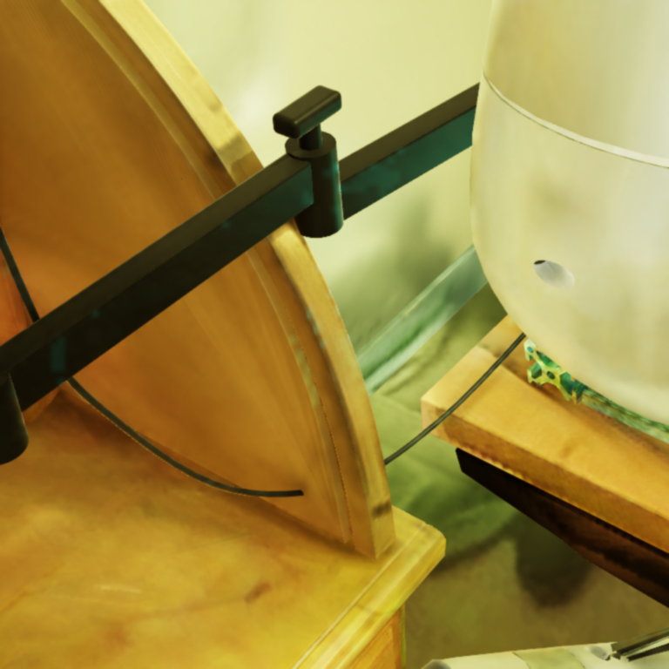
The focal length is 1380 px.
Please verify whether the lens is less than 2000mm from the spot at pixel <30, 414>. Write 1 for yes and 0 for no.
1
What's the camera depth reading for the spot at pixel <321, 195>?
695mm
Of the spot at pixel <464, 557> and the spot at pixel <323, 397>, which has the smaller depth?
the spot at pixel <323, 397>
